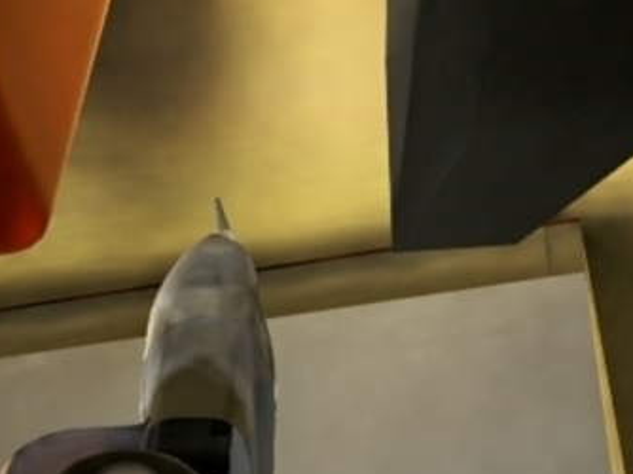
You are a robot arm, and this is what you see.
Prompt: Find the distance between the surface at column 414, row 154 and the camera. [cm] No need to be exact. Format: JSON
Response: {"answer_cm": 27}

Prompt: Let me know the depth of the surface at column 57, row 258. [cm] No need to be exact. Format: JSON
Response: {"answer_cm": 44}

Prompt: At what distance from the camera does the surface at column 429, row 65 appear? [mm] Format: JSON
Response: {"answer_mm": 271}

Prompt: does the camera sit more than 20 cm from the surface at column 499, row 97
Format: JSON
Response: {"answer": true}

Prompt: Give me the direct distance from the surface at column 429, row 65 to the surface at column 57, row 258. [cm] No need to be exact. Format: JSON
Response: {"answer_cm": 20}

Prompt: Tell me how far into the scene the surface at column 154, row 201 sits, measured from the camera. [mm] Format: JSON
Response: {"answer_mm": 430}

